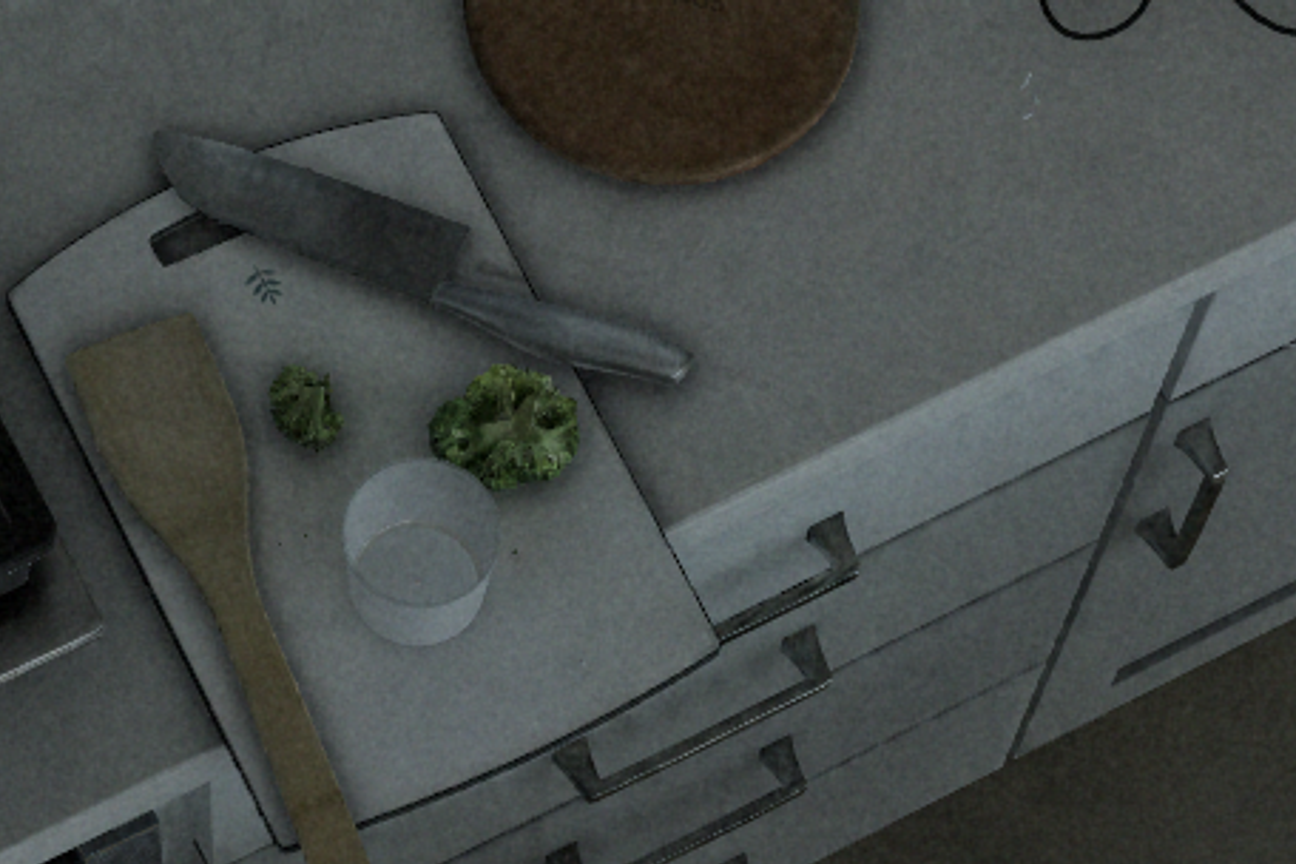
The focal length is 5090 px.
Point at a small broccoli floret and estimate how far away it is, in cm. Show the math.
Pixel: (302, 402)
Edges: (289, 363), (319, 451)
Size in the image = √((319 - 289)² + (451 - 363)²) = 93 px
Real size ≈ 4.3 cm
Depth = focal length · real size / size in the image = 5090 · 4.3 / 93 = 235.3 cm
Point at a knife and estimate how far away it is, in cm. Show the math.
Pixel: (262, 211)
Edges: (153, 144), (687, 368)
Size in the image = √((687 - 153)² + (368 - 144)²) = 579 px
Real size ≈ 26.3 cm
Depth = focal length · real size / size in the image = 5090 · 26.3 / 579 = 231.2 cm
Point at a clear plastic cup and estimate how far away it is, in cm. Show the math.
Pixel: (436, 567)
Edges: (422, 458), (422, 645)
Size in the image = 645 - 458 = 187 px
Real size ≈ 8.3 cm
Depth = focal length · real size / size in the image = 5090 · 8.3 / 187 = 225.9 cm
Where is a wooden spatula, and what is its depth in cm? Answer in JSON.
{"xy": [132, 410], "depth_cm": 224.3}
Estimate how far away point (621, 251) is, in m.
2.31
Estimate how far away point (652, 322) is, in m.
2.30
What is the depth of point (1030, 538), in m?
2.66
